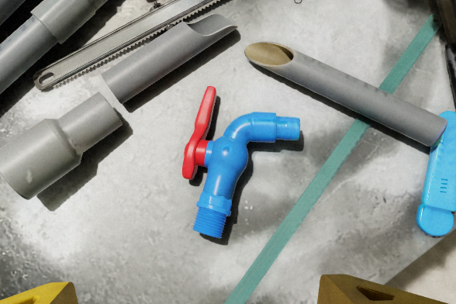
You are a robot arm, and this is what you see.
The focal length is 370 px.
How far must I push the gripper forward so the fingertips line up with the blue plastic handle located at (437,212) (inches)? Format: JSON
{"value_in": 5.7}
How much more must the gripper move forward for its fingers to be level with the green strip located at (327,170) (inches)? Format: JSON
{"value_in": 6.7}
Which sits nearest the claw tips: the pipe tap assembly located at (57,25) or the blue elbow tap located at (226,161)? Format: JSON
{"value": "blue elbow tap"}
